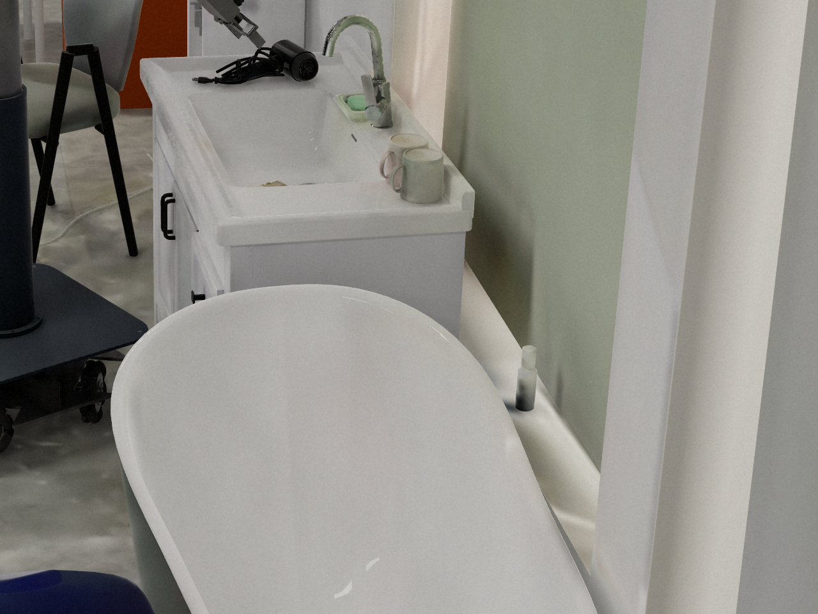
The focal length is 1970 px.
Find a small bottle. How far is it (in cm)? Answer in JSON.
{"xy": [521, 403], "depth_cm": 376.7}
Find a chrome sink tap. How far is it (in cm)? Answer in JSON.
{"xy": [374, 112], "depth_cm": 419.4}
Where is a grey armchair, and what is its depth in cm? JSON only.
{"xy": [103, 52], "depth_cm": 554.1}
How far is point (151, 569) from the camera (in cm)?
323.1
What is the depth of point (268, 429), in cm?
370.1
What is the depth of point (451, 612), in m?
3.58
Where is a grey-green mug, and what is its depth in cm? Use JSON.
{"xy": [418, 181], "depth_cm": 388.3}
